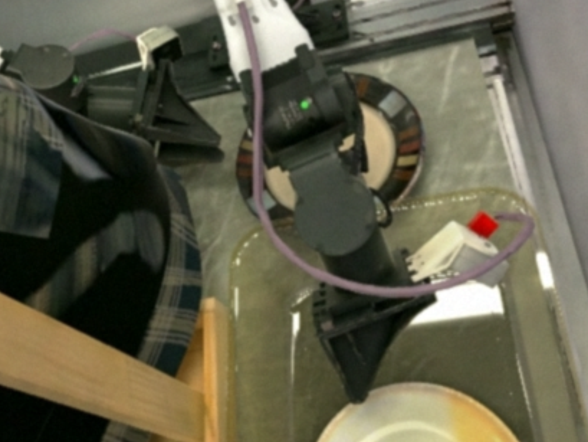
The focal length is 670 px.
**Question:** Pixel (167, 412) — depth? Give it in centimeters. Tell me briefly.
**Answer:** Close to 59.2cm.

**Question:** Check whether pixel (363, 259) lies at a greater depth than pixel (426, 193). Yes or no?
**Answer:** no

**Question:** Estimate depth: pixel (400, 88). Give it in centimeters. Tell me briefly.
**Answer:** 82.7cm.

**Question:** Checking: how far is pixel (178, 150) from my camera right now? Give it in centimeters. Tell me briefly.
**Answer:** Its depth is about 77.1cm.

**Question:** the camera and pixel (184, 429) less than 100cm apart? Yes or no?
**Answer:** yes

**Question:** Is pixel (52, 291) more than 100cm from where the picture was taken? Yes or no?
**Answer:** no

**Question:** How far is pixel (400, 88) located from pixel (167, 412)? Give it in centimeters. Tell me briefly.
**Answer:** About 47.3cm.

